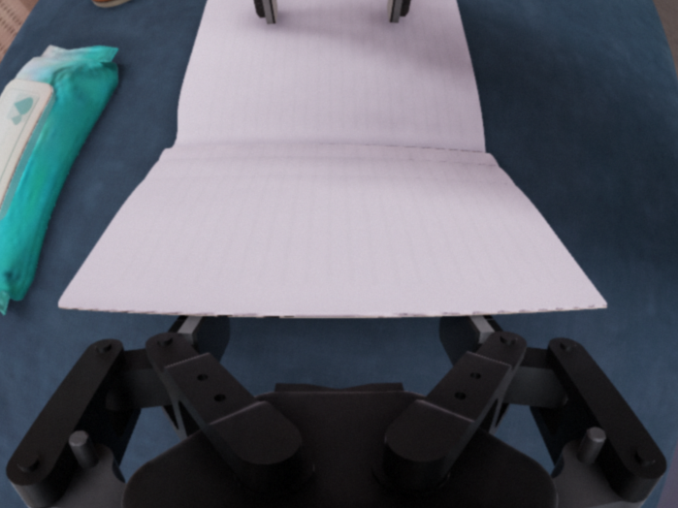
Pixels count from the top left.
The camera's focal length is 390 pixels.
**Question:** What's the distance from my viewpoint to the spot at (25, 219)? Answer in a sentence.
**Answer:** I'd estimate 206 millimeters.

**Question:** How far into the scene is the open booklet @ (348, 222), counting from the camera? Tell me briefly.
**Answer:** Somewhere near 163 millimeters.

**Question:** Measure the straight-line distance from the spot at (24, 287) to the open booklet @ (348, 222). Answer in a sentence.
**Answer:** My estimate is 239 millimeters.

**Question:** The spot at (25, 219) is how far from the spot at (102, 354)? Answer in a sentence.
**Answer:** My estimate is 196 millimeters.

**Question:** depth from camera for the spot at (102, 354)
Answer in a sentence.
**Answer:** It's about 93 millimeters away.

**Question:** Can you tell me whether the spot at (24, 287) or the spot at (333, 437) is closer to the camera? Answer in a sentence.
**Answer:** The spot at (333, 437) sits closer.

